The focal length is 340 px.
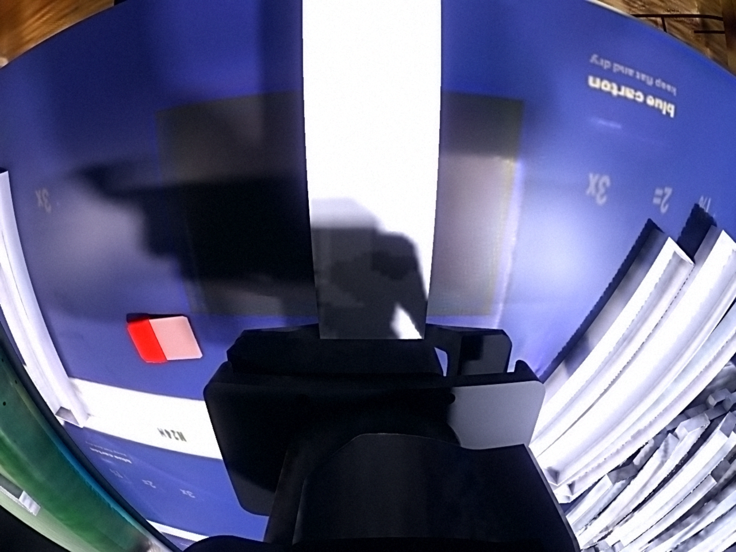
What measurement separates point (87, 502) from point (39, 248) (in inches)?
16.32

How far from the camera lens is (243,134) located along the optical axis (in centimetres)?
17.1

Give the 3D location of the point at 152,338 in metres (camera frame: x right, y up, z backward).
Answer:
(-0.167, -0.049, -0.226)

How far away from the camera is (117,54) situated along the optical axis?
141mm

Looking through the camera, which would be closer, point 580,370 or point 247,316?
point 247,316

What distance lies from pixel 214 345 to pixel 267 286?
0.07 metres

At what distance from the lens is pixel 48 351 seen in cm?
23.8

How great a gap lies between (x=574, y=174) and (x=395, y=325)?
5.65 inches

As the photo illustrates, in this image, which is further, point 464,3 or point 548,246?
point 548,246

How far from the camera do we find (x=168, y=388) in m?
0.26

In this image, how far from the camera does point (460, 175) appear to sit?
0.598 ft

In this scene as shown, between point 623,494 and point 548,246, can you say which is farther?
point 623,494

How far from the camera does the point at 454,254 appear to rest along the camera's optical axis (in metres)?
0.20

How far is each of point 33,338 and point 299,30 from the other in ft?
1.30

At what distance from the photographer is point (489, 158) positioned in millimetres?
177

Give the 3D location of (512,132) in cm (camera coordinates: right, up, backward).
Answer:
(8.2, 8.1, -17.0)

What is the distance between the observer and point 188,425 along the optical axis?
0.940ft

